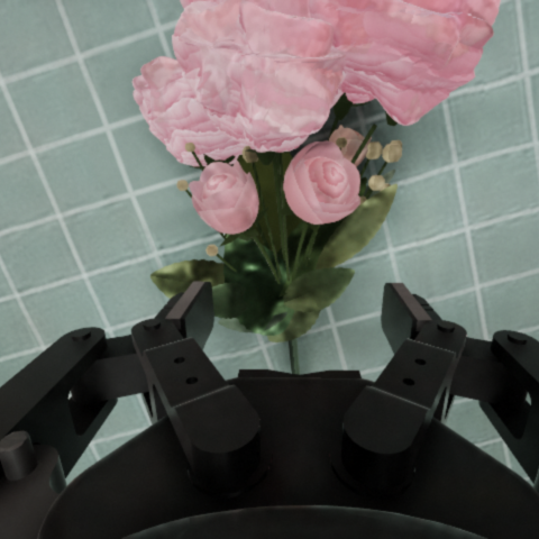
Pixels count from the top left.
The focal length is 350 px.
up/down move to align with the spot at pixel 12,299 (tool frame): down by 3.1 cm
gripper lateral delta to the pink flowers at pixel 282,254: left by 0.8 cm
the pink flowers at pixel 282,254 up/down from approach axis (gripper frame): up by 1.1 cm
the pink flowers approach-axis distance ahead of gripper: 3.4 cm
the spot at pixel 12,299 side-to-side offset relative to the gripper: left by 18.8 cm
